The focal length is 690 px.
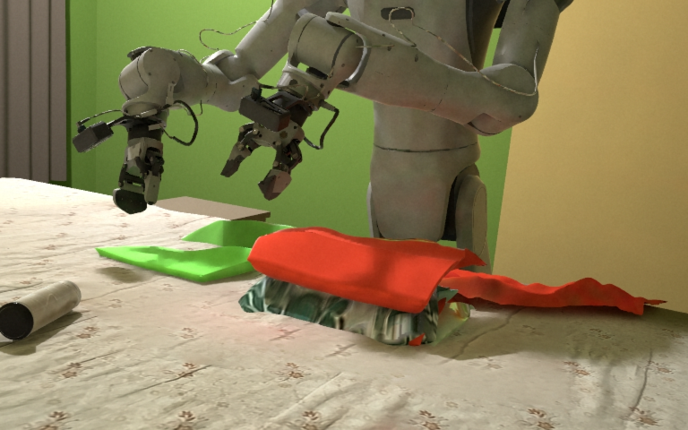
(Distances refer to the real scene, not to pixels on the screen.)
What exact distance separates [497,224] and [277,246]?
6.576 feet

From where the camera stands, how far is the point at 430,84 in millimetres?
1092

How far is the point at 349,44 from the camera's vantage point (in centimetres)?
103.4

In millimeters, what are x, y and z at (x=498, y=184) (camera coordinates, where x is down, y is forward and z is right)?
(-122, 2799, 626)

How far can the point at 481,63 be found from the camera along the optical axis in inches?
54.19

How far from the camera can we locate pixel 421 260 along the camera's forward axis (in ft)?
2.902

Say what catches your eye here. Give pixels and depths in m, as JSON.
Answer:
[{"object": "cream cylinder", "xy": [28, 317], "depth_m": 0.737}, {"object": "crumpled red fabric", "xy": [489, 289], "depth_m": 0.998}]

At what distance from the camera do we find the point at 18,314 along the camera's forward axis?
2.409ft

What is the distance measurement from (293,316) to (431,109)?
0.438m

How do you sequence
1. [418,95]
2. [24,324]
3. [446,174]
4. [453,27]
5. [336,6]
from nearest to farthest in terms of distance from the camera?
[24,324]
[418,95]
[453,27]
[446,174]
[336,6]

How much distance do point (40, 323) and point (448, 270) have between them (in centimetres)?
47.9

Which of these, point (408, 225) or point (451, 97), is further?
point (408, 225)

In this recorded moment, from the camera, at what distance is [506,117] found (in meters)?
1.124

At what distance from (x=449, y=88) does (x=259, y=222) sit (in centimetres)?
45.8

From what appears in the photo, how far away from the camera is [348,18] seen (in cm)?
105.2

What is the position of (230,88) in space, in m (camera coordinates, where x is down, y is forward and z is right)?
(-0.271, 1.477, -0.242)

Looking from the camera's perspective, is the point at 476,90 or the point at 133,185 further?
the point at 133,185

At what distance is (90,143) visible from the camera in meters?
1.111
